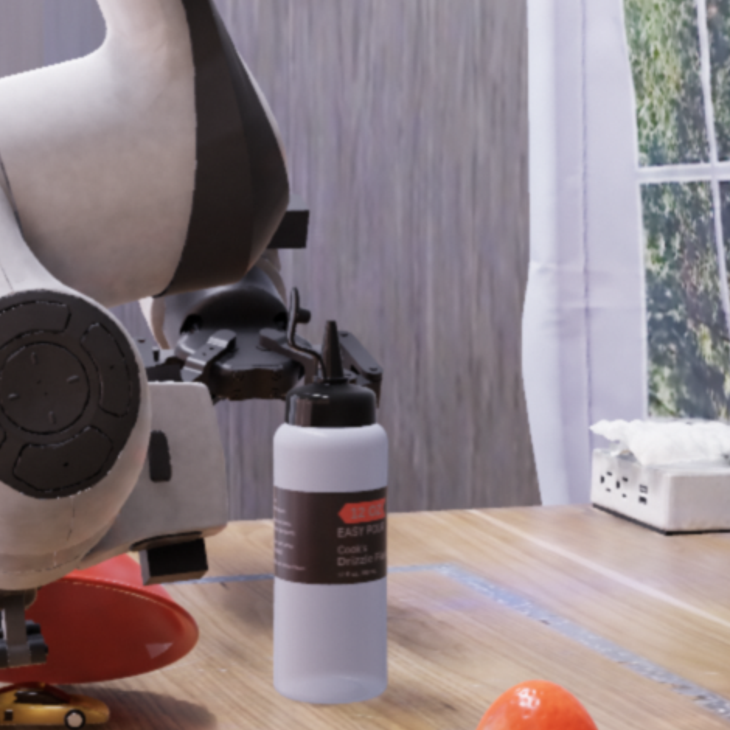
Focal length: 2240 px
### Who is nearer to the camera, the white bottle at <330, 561> or the crumpled white cloth at <713, 444>? Format: JSON
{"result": "white bottle"}

### Depth ordering question: the yellow toy car at <56, 707> in front of the surface at <598, 643> relative to the camera? Format: JSON
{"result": true}

### The white bottle at <330, 561> and the crumpled white cloth at <713, 444>: distance? Measure in metres. Roughly is fine. Format: JSON
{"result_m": 0.6}

